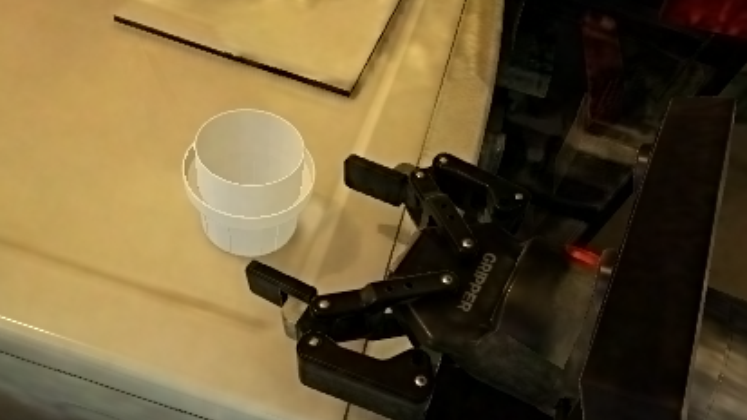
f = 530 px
[request] Could you tell me the width of the white round plastic container @ (232, 156)?
a) 7 centimetres
b) 10 centimetres
[reply] a
